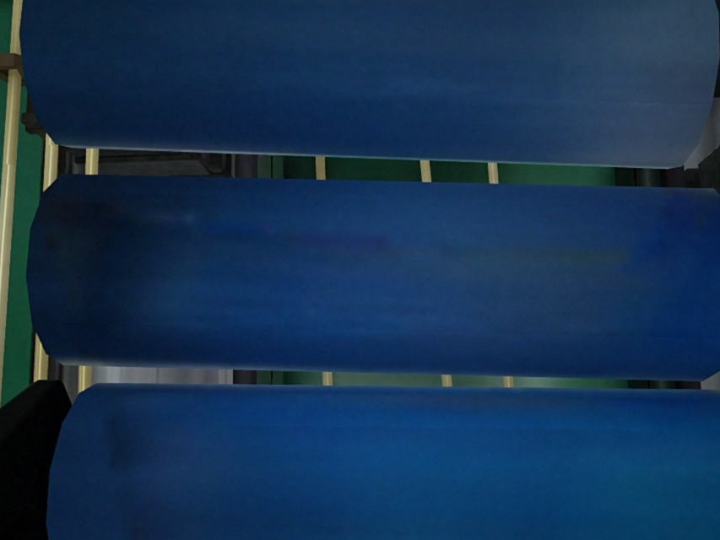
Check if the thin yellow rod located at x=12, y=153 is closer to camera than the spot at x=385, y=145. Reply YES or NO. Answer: NO.
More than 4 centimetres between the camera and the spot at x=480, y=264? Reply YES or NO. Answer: YES.
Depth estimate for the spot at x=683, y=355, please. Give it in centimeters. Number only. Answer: 8.9
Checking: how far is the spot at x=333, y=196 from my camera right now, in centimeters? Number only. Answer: 9.2
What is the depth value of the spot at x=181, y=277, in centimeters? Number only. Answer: 8.8
